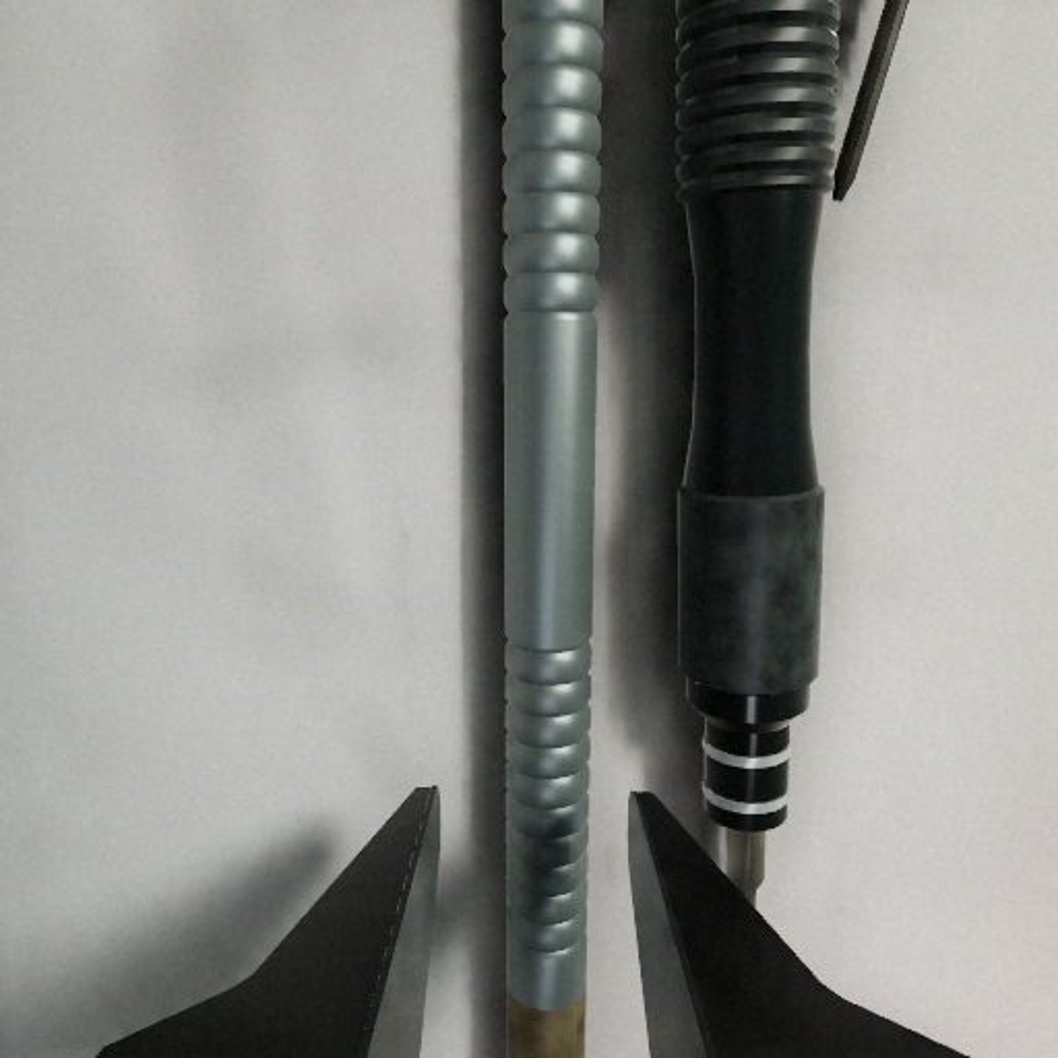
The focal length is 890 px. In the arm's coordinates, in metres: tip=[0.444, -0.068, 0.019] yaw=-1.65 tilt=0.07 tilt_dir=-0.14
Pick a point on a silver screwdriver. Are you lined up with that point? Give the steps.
Silver screwdriver: pixel (558, 277)
Where the gripper would land: (535, 780)
Gap right in the image: about 0.002 m
Gap up in the image: about 0.044 m
Image right, in the arm's axes = (cos(yaw), sin(yaw)) = (cos(-1.65), sin(-1.65)) = (-0.079, -0.997)
Image up, in the arm's axes = (-sin(yaw), cos(yaw)) = (0.997, -0.079)
Move = gap right * image right + gap up * image up = 0.002 * (-0.079, -0.997) + 0.044 * (0.997, -0.079) = (0.044, -0.005) m
Goal = tip + move = (0.444, -0.068) + (0.044, -0.005) = (0.488, -0.073) m
Distance to move = sqrt(0.044^2 + (-0.005)^2) = 0.044 m
Lined up (within 0.02 m)? 0.044 >= 0.02, so no
